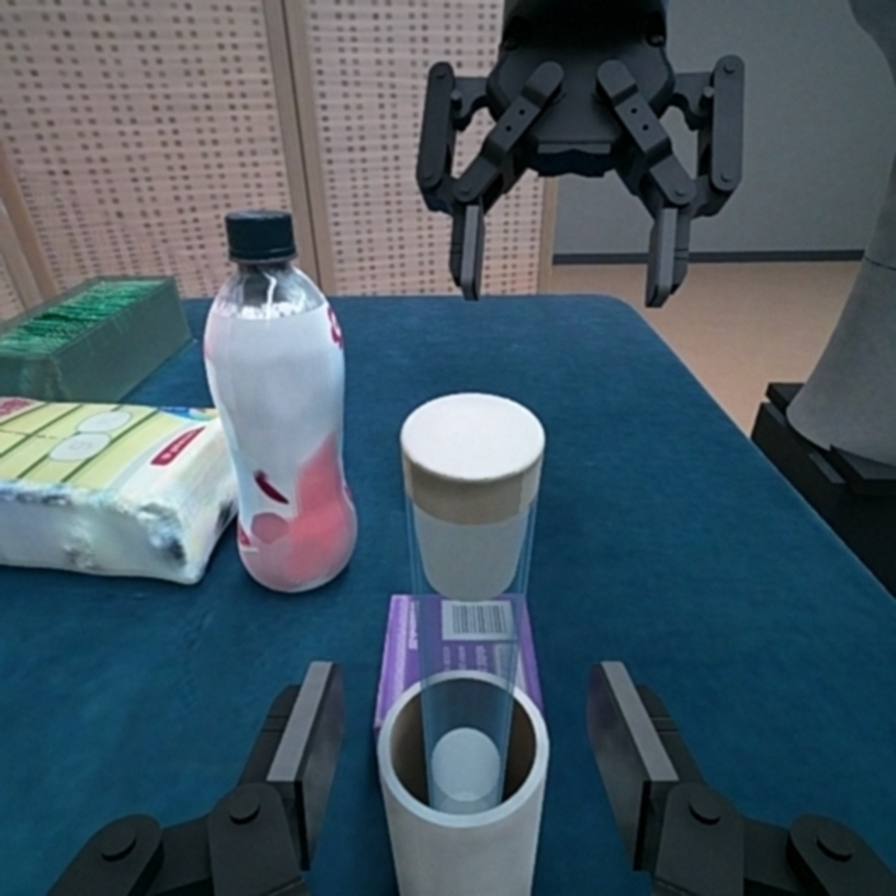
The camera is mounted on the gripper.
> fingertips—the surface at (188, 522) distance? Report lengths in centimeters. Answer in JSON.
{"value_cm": 24}
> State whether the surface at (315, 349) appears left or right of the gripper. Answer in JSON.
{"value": "left"}
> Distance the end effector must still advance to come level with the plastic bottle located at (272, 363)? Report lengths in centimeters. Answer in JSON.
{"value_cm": 14}
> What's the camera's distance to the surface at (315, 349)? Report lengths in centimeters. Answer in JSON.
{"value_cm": 27}
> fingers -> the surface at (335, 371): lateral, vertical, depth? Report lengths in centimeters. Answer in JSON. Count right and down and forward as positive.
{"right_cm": -6, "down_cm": -6, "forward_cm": 16}
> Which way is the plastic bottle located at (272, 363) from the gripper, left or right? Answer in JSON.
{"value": "left"}
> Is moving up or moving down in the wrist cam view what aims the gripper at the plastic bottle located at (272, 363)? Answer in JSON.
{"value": "up"}
